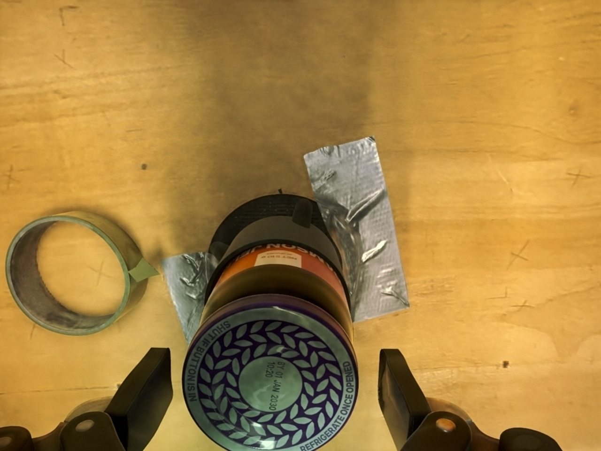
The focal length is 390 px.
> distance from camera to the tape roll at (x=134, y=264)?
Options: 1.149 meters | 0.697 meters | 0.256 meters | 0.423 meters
0.256 meters
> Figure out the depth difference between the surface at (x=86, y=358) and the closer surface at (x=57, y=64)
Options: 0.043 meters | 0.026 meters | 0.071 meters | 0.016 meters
0.043 meters
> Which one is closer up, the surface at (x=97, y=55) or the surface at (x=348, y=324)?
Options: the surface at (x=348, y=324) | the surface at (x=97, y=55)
the surface at (x=348, y=324)
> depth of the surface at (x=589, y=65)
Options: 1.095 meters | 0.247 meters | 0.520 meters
0.247 meters
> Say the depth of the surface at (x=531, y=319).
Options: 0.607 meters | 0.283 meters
0.283 meters
